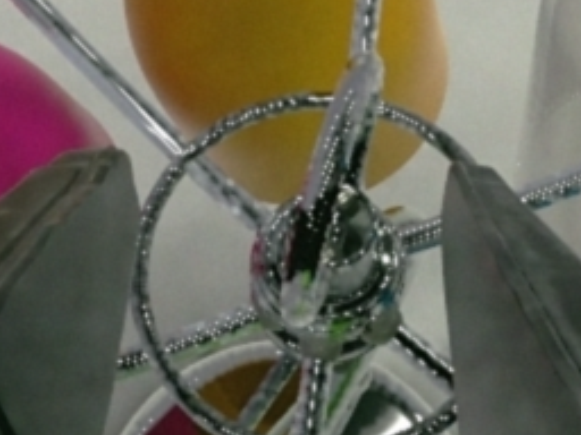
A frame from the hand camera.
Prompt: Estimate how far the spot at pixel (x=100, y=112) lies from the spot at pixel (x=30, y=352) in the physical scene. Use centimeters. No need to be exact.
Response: 44 centimeters

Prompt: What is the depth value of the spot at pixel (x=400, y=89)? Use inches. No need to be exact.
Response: 11 inches

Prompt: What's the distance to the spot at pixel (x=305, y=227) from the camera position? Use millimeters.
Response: 126 millimeters

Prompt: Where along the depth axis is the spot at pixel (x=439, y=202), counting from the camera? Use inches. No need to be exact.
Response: 21 inches

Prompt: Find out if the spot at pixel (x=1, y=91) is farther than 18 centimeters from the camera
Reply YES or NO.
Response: YES

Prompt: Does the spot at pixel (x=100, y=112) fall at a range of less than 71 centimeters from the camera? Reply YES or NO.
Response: YES

